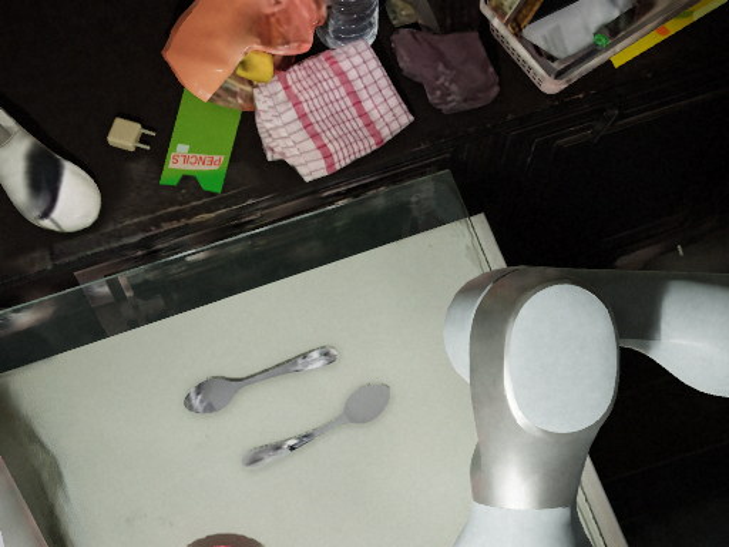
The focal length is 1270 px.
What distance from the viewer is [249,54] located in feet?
4.81

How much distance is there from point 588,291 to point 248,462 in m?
0.69

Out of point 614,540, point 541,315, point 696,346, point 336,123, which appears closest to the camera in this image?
point 541,315

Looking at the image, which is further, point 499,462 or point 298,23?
point 298,23

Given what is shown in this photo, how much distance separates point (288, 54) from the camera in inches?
57.48

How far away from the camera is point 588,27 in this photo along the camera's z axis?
1.51 m

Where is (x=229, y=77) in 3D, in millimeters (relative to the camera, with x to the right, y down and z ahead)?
(-158, -229, 1482)

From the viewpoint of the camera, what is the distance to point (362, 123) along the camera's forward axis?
58.66 inches

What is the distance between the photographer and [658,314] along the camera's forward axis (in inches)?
34.06

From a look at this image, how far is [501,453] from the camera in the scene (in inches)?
32.05

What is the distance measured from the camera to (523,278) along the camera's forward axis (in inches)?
31.94

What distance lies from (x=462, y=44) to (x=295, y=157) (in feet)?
0.78

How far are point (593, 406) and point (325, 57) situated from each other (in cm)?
80.4

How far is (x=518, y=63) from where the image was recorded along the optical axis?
154.1 cm

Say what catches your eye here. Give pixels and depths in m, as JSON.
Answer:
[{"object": "metal spoon", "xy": [365, 402], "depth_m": 1.436}, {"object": "dark purple rag", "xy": [460, 76], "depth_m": 1.502}, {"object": "cream power plug", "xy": [127, 136], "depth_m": 1.483}, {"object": "white shoe", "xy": [49, 201], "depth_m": 1.432}, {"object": "green carton", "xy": [214, 124], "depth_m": 1.505}, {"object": "red checked cloth", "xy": [353, 113], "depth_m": 1.490}]

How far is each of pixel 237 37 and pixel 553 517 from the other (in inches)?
31.81

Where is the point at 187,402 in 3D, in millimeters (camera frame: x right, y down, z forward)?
(-200, 146, 1431)

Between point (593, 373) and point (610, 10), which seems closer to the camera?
point (593, 373)
